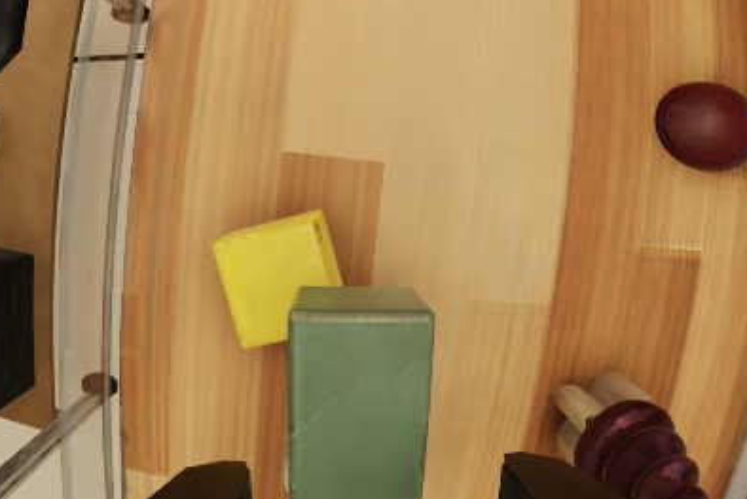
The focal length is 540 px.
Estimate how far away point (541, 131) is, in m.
0.16
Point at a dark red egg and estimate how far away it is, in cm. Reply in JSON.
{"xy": [732, 137], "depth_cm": 14.6}
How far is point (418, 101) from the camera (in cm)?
16.2
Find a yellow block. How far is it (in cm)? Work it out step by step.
Position in the image: (255, 279)
Endpoints: (225, 294), (337, 265)
Span in the image = √((337 - 225)² + (294 - 265)²) = 116 px
Real span ≈ 3.1 cm
Distance = focal length · real span / span in the image = 540 · 3.1 / 116 = 14.4 cm
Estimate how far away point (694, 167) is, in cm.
16.0
